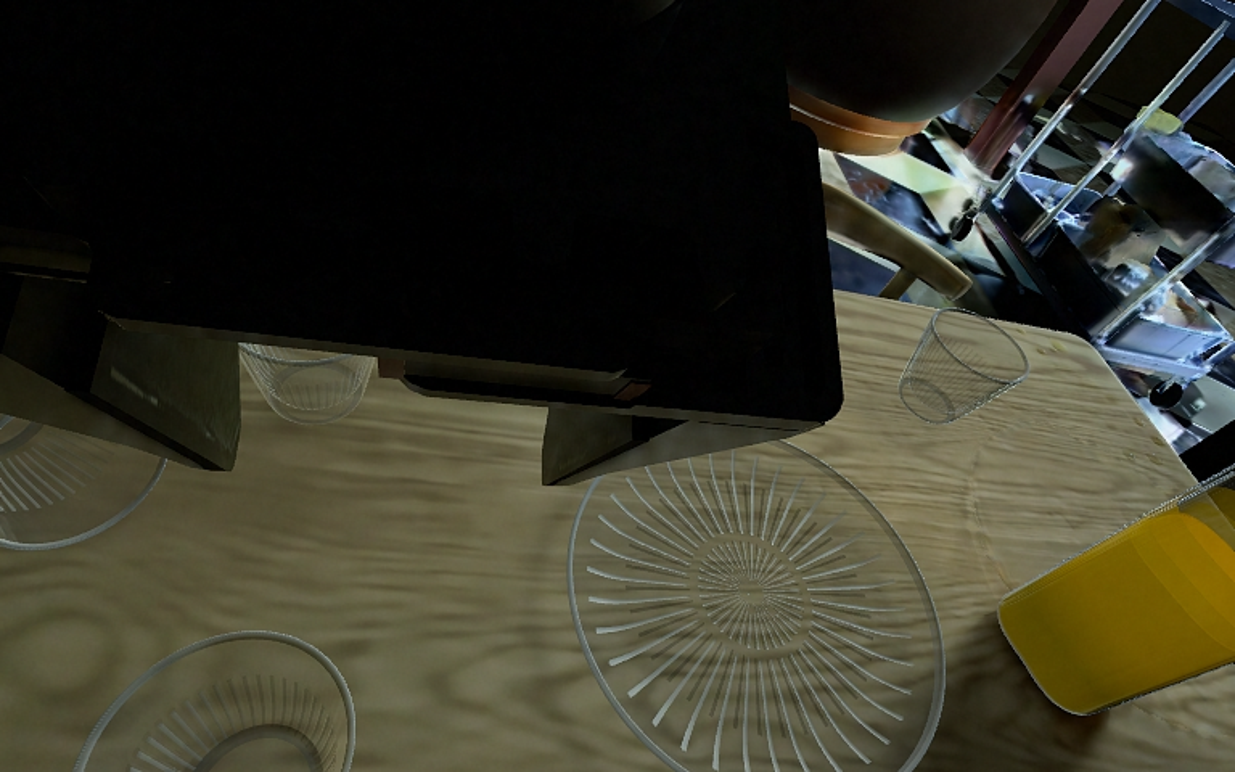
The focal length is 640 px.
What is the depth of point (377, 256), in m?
0.063
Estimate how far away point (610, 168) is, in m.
0.069
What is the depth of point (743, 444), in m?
0.109
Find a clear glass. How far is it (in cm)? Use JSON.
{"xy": [944, 370], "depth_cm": 53.0}
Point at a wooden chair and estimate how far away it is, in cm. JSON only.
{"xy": [851, 227], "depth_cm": 82.0}
